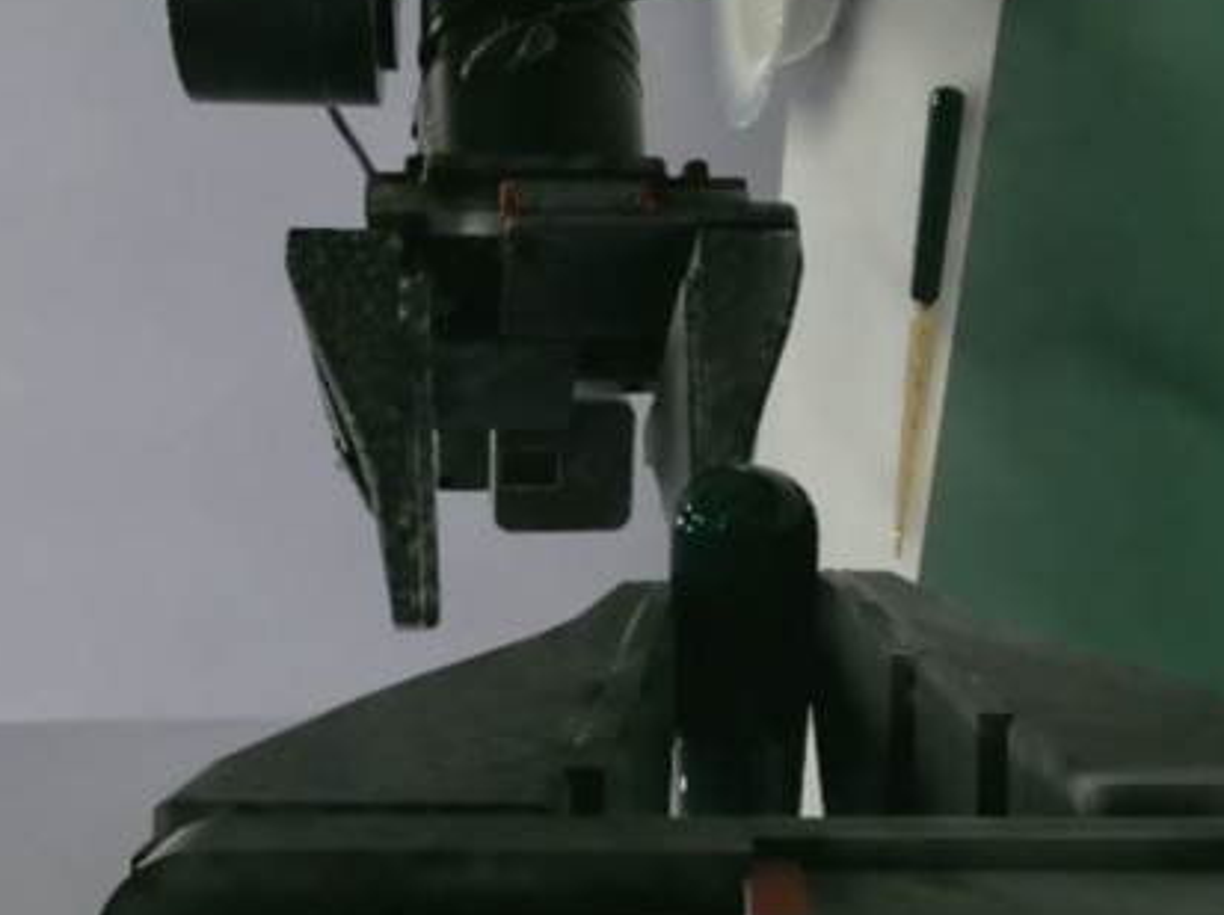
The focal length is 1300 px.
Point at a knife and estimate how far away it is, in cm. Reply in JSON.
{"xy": [940, 108], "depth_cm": 47.8}
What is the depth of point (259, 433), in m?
0.856
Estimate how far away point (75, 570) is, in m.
0.869
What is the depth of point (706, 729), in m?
0.138
